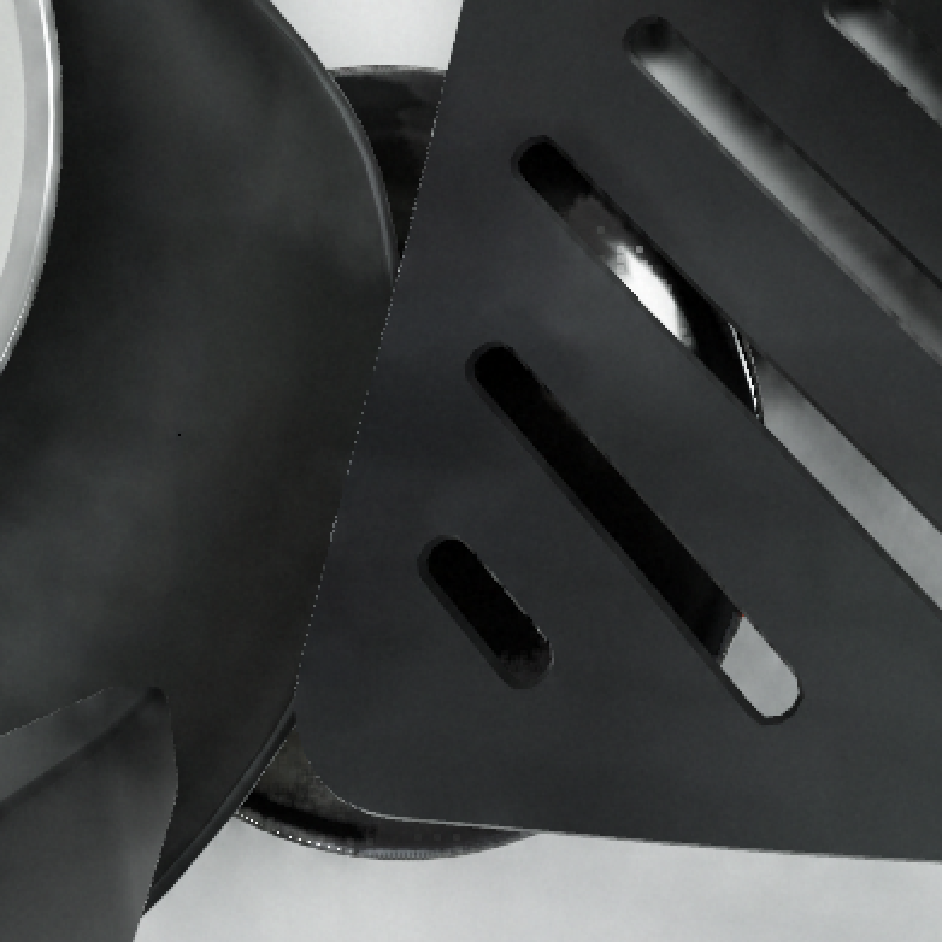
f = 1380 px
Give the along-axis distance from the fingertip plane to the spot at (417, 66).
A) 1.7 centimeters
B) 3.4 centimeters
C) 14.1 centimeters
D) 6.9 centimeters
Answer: D)
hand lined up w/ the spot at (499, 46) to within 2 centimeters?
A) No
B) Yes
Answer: A)
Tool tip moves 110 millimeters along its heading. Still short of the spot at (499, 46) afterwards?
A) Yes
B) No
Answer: B)
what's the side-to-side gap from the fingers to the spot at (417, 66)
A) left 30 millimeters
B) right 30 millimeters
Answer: A)
